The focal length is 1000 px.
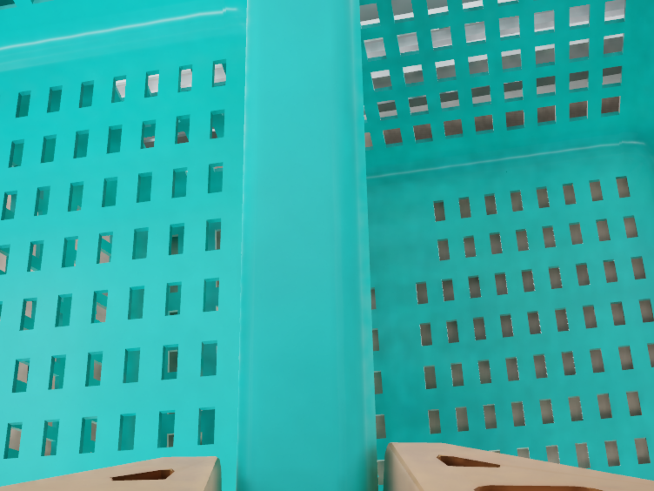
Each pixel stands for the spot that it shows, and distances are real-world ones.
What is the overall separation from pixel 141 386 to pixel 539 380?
15.7cm

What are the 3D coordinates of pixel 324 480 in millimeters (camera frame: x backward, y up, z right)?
(-93, -22, 0)

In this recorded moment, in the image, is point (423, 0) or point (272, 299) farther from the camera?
point (423, 0)

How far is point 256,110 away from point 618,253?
0.25 m

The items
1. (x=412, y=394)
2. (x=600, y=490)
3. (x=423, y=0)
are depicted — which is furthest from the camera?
(x=412, y=394)

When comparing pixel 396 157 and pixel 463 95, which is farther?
pixel 396 157

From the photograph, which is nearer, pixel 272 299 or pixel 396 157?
pixel 272 299

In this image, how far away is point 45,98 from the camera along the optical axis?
0.26 metres

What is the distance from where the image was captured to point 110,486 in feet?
0.28

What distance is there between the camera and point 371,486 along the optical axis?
96 millimetres

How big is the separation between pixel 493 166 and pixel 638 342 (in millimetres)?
80

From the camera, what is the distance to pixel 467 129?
35.2 centimetres

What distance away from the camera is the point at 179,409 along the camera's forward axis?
8.39 inches

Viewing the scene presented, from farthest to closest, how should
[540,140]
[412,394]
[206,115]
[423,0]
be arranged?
[540,140] → [412,394] → [423,0] → [206,115]

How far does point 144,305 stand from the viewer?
0.744 feet

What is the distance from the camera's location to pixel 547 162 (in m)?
0.36

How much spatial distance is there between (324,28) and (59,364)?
227 mm

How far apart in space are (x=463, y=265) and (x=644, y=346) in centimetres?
6.5

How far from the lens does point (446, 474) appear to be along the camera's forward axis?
0.08 meters

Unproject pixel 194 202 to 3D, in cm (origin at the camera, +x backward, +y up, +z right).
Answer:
(-23.6, 1.0, -3.1)

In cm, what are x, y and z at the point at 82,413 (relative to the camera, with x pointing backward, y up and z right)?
(-21.8, -3.7, -5.4)

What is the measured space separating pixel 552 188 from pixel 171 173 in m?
0.16

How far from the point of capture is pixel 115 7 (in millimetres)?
259
